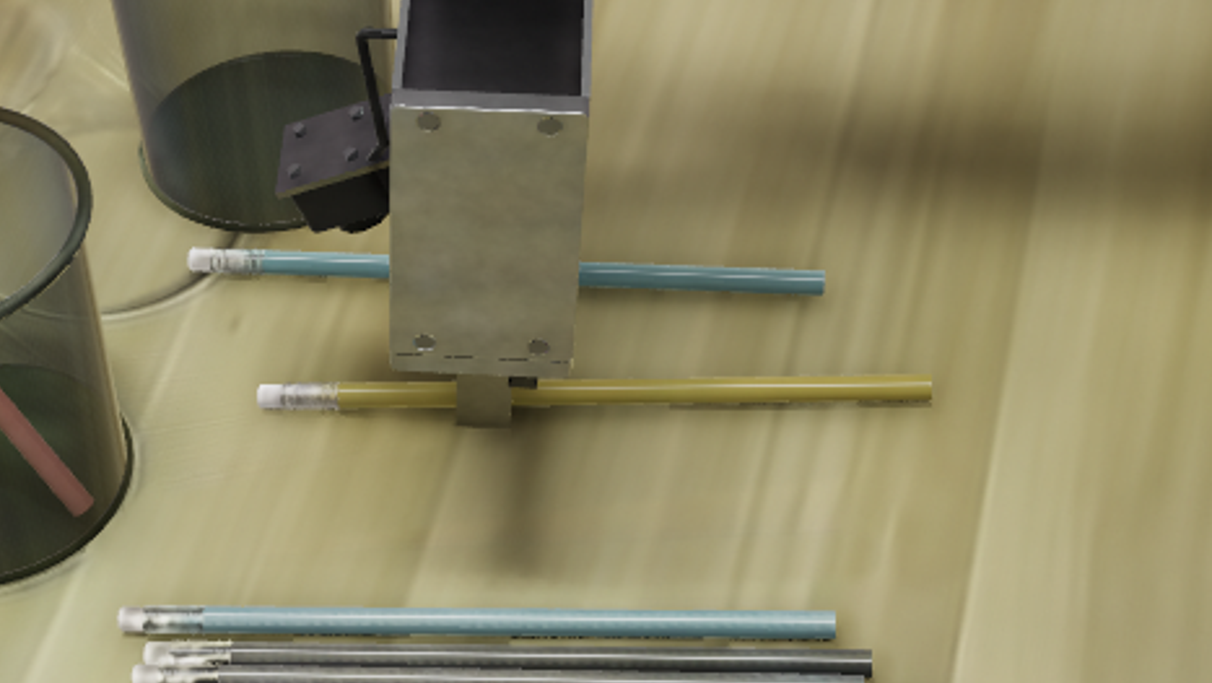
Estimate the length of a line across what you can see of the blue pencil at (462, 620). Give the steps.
Physical size ≈ 18.6 cm
Opposite edges: (117, 618), (835, 624)
Size in pixels = √((835 − 117)² + (624 − 618)²) = 718 px
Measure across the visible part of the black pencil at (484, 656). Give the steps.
Physical size ≈ 18.5 cm
Opposite edges: (145, 650), (871, 663)
Size in pixels = √((871 − 145)² + (663 − 650)²) = 726 px
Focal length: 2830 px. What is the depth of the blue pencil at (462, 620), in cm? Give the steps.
Depth = focal length × physical size / size in pixels = 2830 × 18.6 / 718 = 73.3 cm
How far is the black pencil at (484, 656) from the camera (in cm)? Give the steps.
Depth = focal length × physical size / size in pixels = 2830 × 18.5 / 726 = 72.1 cm
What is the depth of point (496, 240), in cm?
64.6
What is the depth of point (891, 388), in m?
0.771
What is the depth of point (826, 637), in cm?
71.9
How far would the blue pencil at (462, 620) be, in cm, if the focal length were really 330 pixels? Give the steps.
Depth = focal length × physical size / size in pixels = 330 × 18.6 / 718 = 8.5 cm
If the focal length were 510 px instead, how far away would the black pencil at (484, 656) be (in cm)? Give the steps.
Depth = focal length × physical size / size in pixels = 510 × 18.5 / 726 = 13.0 cm
